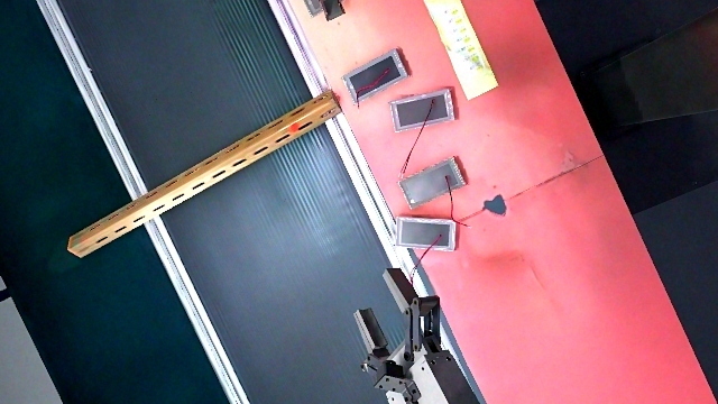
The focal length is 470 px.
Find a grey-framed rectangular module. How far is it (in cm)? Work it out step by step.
Pixel: (368, 76)
Opposite edges: (347, 90), (401, 62)
Span in pixels = √((401 − 347)² + (90 − 62)²) = 61 px
Real span ≈ 11.0 cm
Distance from the camera = focal length × real span ÷ span in pixels = 470 × 11.0 ÷ 61 = 84.8 cm
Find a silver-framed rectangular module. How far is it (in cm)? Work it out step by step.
Pixel: (435, 180)
Opposite edges: (403, 195), (459, 170)
Span in pixels = √((459 − 403)² + (195 − 170)²) = 61 px
Real span ≈ 11.1 cm
Distance from the camera = focal length × real span ÷ span in pixels = 470 × 11.1 ÷ 61 = 85.5 cm
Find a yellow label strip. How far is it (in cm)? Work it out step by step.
Pixel: (460, 26)
Opposite edges: (445, 50), (476, 36)
Span in pixels = √((476 − 445)² + (50 − 36)²) = 34 px
Real span ≈ 5.9 cm
Distance from the camera = focal length × real span ÷ span in pixels = 470 × 5.9 ÷ 34 = 81.6 cm
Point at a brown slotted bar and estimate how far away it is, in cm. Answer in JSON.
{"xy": [224, 159], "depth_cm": 90.9}
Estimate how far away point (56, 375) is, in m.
1.047
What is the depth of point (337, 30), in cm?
87.3
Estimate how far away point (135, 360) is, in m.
1.011
